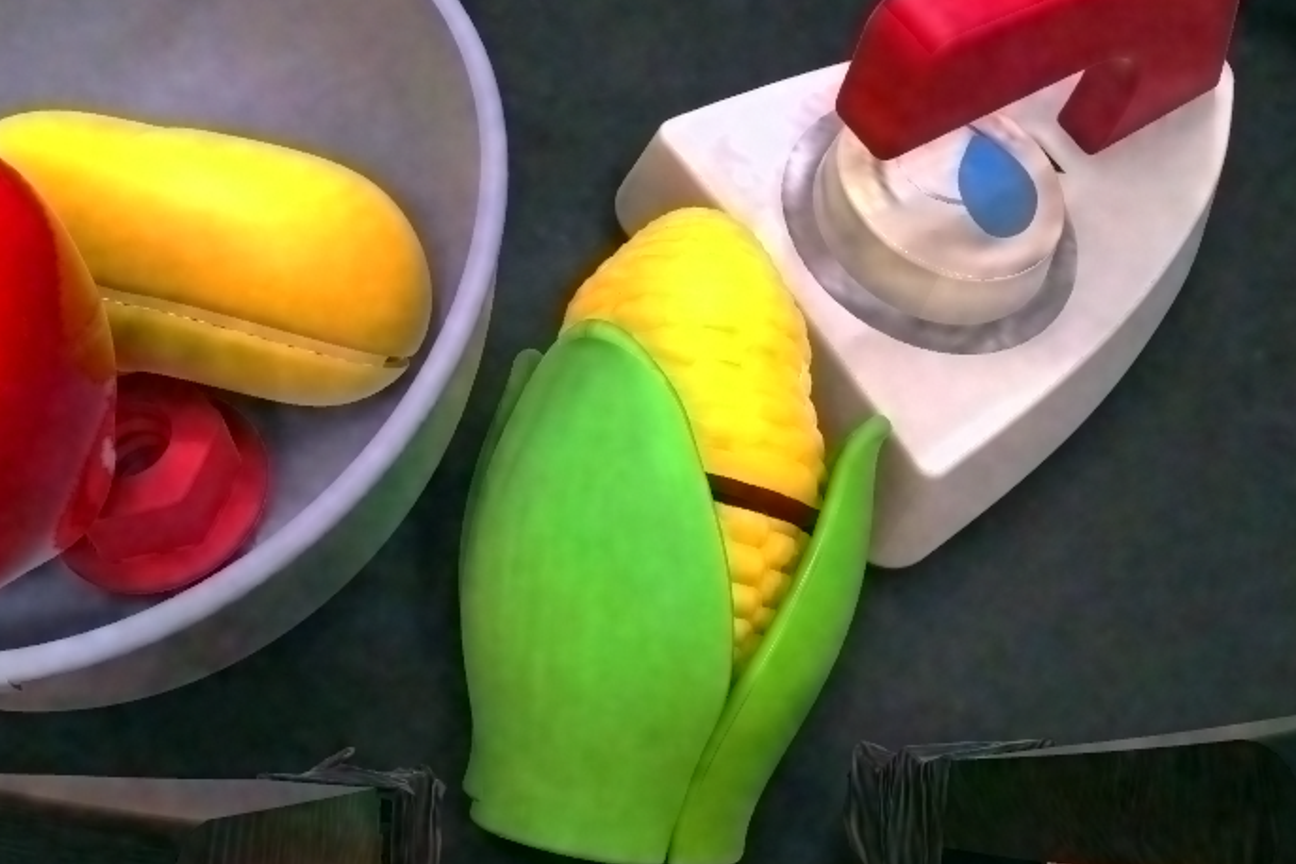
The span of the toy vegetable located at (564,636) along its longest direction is 0.06 m.
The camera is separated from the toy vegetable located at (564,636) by 0.10 m.
